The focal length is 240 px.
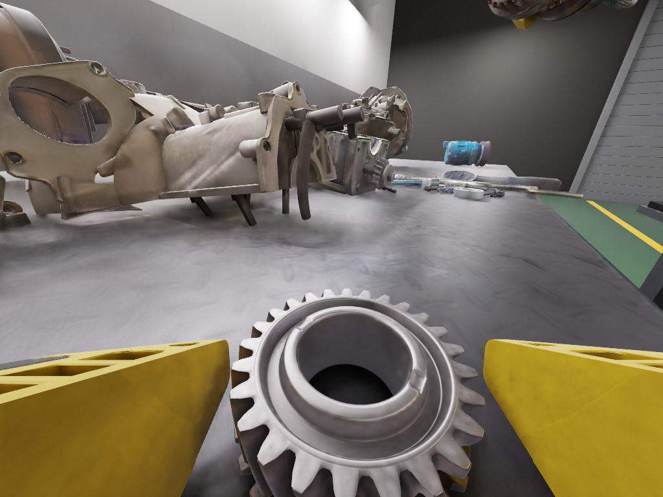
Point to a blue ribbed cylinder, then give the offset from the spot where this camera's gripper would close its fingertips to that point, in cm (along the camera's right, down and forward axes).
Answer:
[479,156], offset (76.5, -51.8, 117.4)

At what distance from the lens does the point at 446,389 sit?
0.062 m

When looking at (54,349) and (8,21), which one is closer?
(54,349)

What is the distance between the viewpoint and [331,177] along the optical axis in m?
0.288

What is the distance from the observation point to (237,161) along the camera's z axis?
0.214 meters

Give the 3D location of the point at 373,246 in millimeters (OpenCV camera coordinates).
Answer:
(39, -2, 221)

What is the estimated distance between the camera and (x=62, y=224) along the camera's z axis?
0.248 metres

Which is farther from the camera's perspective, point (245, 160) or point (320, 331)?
point (245, 160)

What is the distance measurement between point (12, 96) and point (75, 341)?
0.509m

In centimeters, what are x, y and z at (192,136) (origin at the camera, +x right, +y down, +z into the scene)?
(-14.2, -11.5, 24.5)

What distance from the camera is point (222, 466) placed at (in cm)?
6.7

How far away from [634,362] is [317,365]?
0.256 feet

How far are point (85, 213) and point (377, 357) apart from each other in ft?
1.083

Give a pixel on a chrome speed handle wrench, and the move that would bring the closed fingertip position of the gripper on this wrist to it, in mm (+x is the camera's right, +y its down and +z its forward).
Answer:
(548, 192), offset (464, -158, 445)

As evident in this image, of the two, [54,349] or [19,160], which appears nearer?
[54,349]

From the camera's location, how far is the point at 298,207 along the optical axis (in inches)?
13.74

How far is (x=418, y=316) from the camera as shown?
0.085 m

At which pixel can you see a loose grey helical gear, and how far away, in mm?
(288,444), 47 mm

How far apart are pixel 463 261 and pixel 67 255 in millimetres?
310

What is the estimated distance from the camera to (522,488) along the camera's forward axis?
0.065 meters
